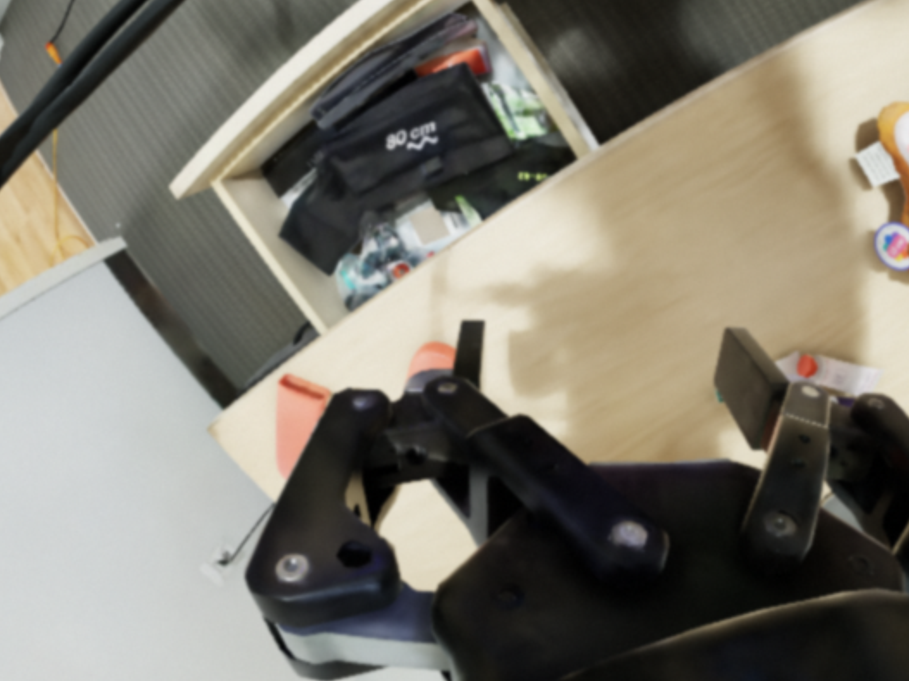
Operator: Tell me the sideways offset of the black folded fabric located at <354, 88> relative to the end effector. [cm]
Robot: 17.1 to the left
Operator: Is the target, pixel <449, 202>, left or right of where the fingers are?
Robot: left
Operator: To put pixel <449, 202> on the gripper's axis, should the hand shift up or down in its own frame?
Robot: down
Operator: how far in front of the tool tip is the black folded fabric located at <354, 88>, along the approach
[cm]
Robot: 33.0
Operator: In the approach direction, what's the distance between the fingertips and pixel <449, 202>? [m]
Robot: 0.371
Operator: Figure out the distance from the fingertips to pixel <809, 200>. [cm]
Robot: 22.9
